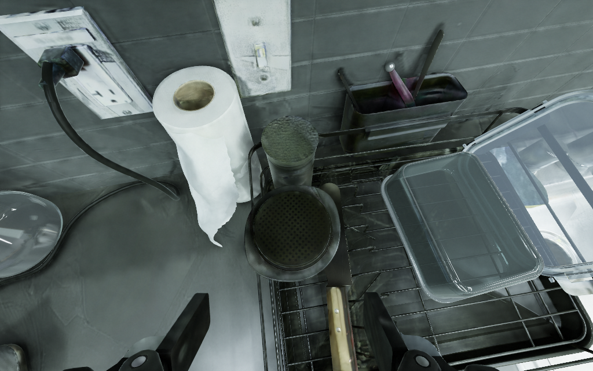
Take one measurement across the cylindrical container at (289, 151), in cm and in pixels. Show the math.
Real size ≈ 4.9 cm
Opposite edges: (265, 153), (316, 149)
Size in pixels = √((316 − 265)² + (153 − 149)²) = 51 px
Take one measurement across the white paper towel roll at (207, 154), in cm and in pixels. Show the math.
Real size ≈ 9.1 cm
Opposite edges: (181, 166), (251, 137)
Size in pixels = √((251 − 181)² + (166 − 137)²) = 76 px
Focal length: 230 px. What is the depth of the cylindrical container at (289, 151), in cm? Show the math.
Depth = focal length × real size ÷ size in pixels = 230 × 4.9 ÷ 51 = 22.1 cm
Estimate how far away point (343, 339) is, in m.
0.246
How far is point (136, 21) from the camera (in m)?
0.194
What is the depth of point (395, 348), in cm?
8.9
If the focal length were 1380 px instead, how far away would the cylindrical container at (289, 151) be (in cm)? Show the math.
Depth = focal length × real size ÷ size in pixels = 1380 × 4.9 ÷ 51 = 132.6 cm
